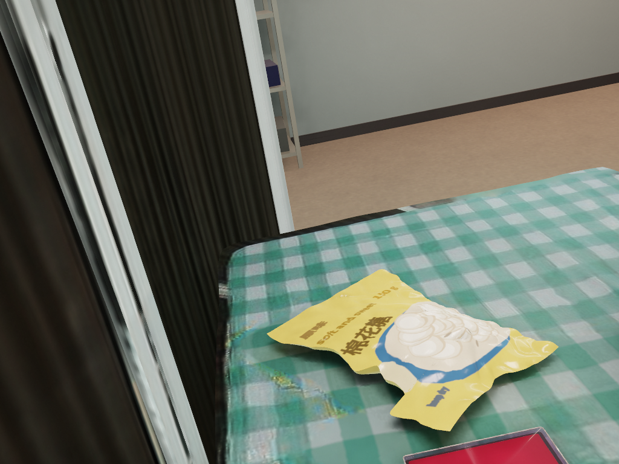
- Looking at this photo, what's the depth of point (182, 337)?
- 102 cm from the camera.
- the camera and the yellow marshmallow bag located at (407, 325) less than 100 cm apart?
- yes
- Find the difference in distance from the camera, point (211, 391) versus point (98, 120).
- Approximately 30 cm.
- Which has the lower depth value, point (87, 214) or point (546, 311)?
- Point (87, 214) is closer to the camera.
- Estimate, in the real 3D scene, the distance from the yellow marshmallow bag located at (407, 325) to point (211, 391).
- Best guess: 67 cm.
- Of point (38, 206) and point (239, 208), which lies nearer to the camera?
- I'd say point (38, 206).
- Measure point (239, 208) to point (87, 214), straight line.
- 84 cm
